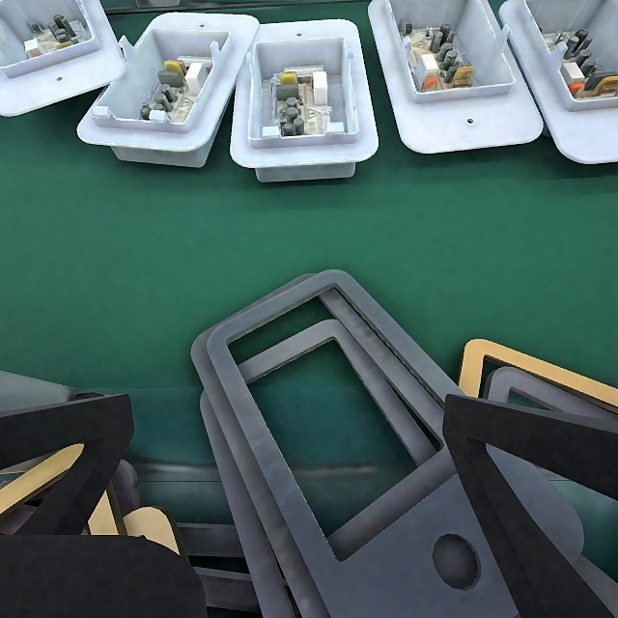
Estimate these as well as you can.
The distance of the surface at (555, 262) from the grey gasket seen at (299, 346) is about 18 centimeters.
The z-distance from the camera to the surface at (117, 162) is 27 centimeters.
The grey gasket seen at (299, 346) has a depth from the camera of 19 centimeters.
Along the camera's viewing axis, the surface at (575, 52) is 28 centimeters out.
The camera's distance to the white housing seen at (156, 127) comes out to 23 centimeters.
